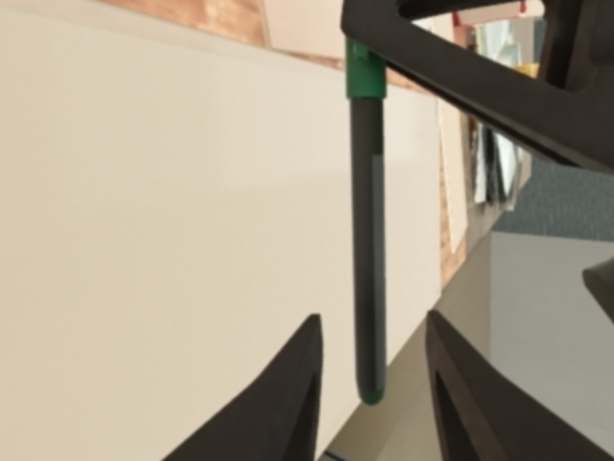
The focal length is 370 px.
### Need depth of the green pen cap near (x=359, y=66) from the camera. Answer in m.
The depth of the green pen cap near (x=359, y=66) is 0.09 metres.

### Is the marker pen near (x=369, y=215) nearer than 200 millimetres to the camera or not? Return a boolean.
True

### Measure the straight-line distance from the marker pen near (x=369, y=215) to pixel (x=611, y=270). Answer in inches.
In the real scene, the marker pen near (x=369, y=215) and pixel (x=611, y=270) are separated by 12 inches, point to point.

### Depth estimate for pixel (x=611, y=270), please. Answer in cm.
Looking through the camera, pixel (x=611, y=270) is about 28 centimetres away.

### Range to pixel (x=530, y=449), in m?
Pixel (x=530, y=449) appears at a camera distance of 0.05 metres.

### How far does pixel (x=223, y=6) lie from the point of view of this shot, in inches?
Pixel (x=223, y=6) is at a depth of 6 inches.

